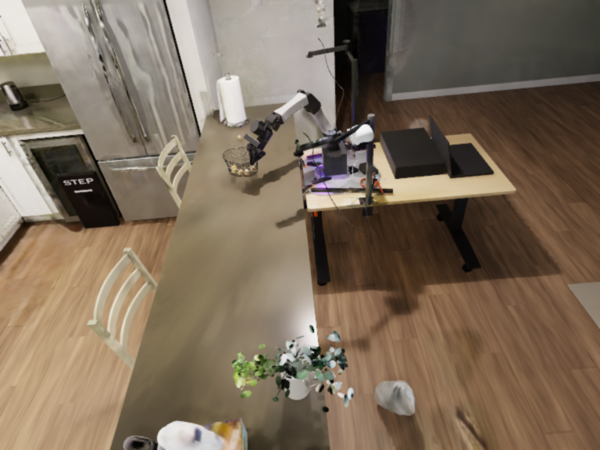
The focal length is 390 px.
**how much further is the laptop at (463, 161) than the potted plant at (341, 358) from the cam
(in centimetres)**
137 cm

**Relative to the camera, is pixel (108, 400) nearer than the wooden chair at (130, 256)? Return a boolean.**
False

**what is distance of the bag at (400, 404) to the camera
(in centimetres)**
176 cm

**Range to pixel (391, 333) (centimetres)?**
243 cm

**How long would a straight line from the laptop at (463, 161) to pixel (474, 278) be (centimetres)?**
82 cm

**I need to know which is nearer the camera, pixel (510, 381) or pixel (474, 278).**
Pixel (510, 381)

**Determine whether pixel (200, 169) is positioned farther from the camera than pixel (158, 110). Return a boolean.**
False

